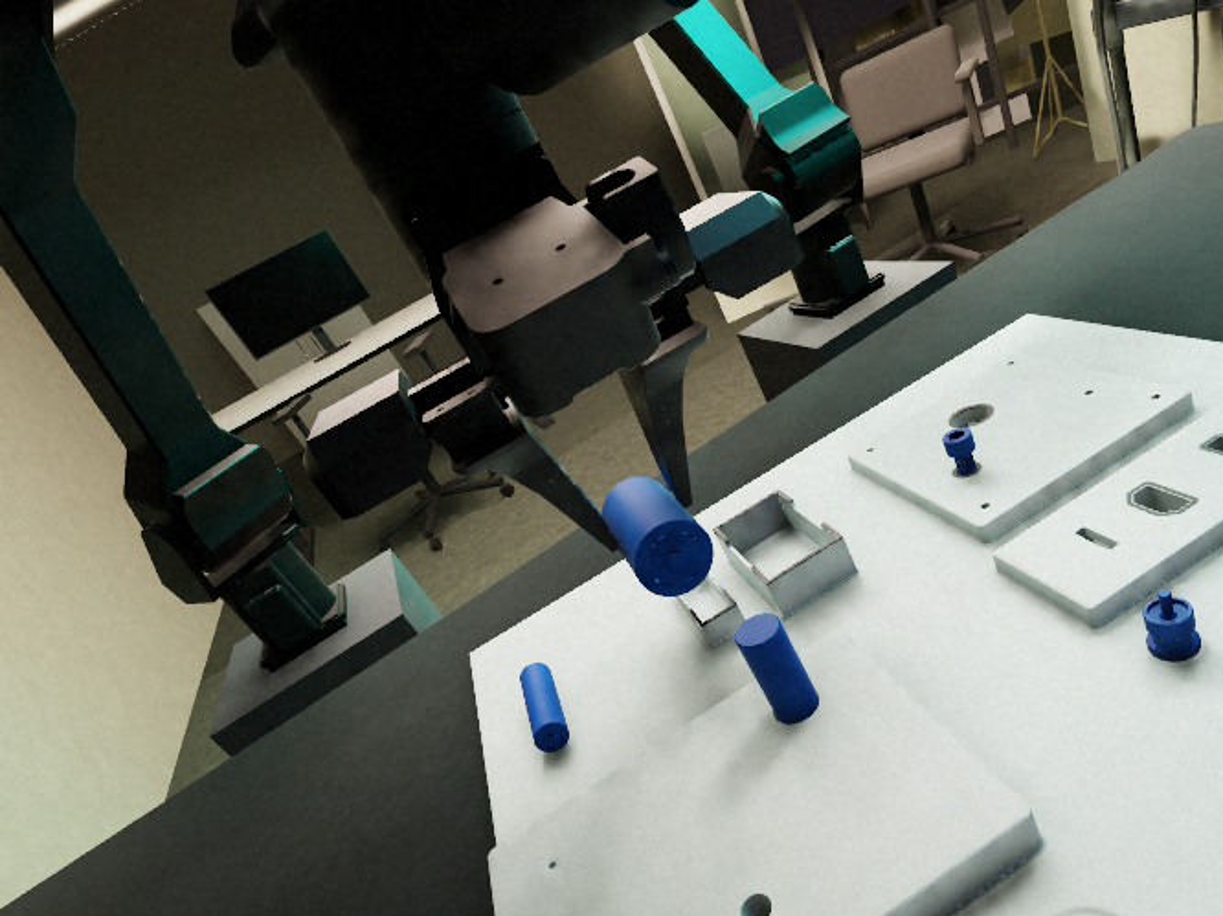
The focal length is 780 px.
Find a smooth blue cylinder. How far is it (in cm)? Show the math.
Pixel: (777, 674)
Edges: (750, 616), (802, 721)
Span in the image = √((802 − 750)² + (721 − 616)²) = 117 px
Physical span ≈ 4.0 cm
Distance from the camera = focal length × physical span / span in the image = 780 × 4.0 / 117 = 26.7 cm
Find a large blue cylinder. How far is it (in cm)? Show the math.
Pixel: (650, 518)
Edges: (624, 557), (689, 514)
Span in the image = √((689 − 624)² + (557 − 514)²) = 78 px
Physical span ≈ 3.1 cm
Distance from the camera = focal length × physical span / span in the image = 780 × 3.1 / 78 = 31.0 cm
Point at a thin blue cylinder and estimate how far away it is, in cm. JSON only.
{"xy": [548, 722], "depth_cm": 32.0}
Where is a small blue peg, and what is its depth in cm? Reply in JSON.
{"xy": [1172, 636], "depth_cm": 22.9}
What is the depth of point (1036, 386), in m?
0.381
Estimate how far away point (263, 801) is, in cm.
40.6
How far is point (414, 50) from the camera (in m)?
0.221
